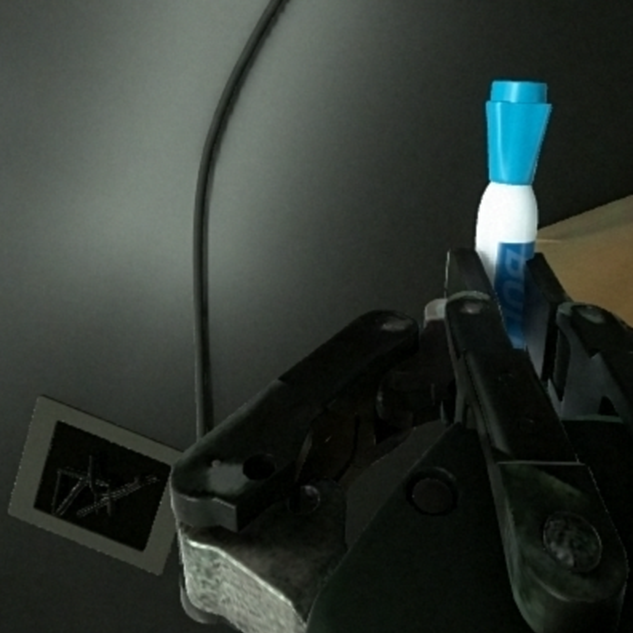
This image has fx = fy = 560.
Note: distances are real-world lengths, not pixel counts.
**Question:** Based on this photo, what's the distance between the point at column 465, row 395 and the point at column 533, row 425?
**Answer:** The straight-line distance between the point at column 465, row 395 and the point at column 533, row 425 is 0.6 in.

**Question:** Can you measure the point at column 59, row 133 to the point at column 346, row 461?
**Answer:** Taking depth into account, the point at column 59, row 133 and the point at column 346, row 461 are 18.3 in apart.

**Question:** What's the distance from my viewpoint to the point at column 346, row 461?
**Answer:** Seen from the camera, the point at column 346, row 461 lies at a depth of 4.5 in.

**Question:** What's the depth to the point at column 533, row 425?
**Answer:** From the lens, the point at column 533, row 425 is about 3.2 in away.

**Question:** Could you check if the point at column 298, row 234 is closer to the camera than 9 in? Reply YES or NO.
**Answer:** NO.

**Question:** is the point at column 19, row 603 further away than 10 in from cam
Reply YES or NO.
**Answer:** YES.

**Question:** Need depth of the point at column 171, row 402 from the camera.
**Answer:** Along the camera's viewing axis, the point at column 171, row 402 is 22.0 in out.

